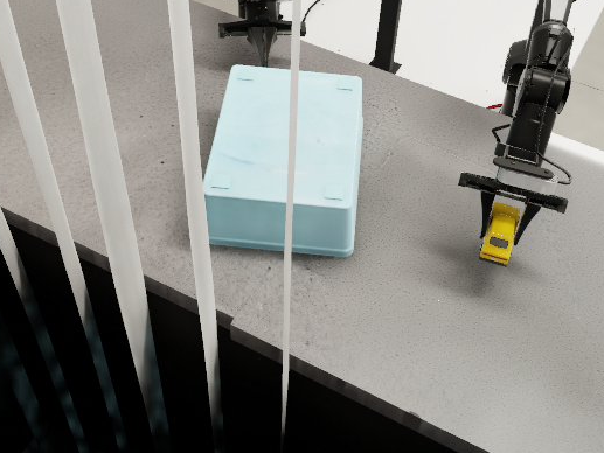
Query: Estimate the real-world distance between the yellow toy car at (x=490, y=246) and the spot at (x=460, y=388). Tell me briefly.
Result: It's about 21 centimetres.
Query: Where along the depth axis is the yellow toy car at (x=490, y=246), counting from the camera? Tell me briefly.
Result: Roughly 118 centimetres.
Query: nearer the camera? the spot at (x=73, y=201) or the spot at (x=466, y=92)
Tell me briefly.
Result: The spot at (x=73, y=201) is nearer the lens.
